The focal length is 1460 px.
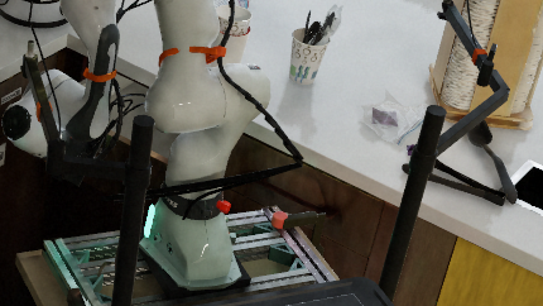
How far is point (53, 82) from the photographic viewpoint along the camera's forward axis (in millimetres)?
2960

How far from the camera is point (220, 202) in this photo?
2794mm

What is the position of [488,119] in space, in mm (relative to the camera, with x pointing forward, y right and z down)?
(3457, 502, -77)

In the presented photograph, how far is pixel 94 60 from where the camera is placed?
2883 mm

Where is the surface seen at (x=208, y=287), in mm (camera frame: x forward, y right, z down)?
(2773, -118, 255)

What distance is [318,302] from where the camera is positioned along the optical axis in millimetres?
2532

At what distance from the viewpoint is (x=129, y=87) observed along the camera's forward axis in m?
3.640

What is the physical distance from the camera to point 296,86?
135.72 inches

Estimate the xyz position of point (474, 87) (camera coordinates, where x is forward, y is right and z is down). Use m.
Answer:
(3.397, 0.462, -0.148)

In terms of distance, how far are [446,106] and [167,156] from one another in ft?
2.153

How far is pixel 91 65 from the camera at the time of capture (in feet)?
9.479

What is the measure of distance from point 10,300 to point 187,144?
4.541 feet

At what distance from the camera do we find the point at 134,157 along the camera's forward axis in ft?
7.548

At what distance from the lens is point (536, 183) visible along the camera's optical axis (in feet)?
10.980
